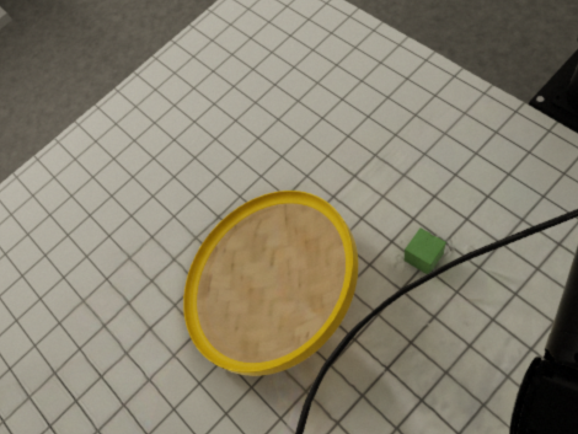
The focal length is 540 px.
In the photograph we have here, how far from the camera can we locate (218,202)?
0.714 metres

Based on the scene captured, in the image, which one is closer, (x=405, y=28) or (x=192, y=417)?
(x=192, y=417)

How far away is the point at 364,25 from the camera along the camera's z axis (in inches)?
31.68

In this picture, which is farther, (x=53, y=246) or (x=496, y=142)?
(x=53, y=246)

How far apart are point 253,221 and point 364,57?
29.9cm

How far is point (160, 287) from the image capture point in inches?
26.53

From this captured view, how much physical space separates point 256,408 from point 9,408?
30.3 cm

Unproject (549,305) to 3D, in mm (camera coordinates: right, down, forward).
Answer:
(281, 96, 582)

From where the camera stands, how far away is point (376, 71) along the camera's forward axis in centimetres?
76.3

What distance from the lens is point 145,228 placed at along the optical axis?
71.6cm

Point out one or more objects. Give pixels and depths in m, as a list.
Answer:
- green cube block (417, 253): 0.598 m
- bamboo steamer lid (288, 245): 0.642 m

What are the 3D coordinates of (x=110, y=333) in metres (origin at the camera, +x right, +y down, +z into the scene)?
(-0.220, 0.144, 0.658)

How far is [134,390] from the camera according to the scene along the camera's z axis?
0.620 metres

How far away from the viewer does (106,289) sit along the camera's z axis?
0.685m

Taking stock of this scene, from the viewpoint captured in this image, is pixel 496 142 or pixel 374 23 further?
pixel 374 23

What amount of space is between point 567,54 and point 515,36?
160 mm

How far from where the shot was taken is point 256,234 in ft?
2.181

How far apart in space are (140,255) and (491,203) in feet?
1.450
